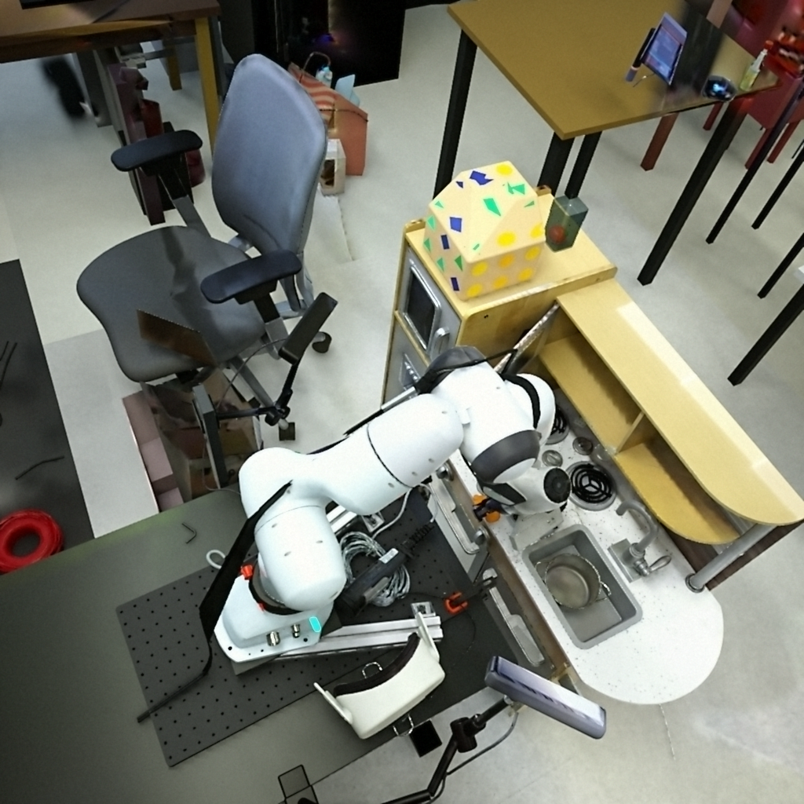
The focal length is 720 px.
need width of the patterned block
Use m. around 0.26 m
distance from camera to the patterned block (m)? around 1.38 m
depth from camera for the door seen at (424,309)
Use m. around 1.61 m
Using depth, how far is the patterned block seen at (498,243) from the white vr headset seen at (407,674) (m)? around 0.80 m
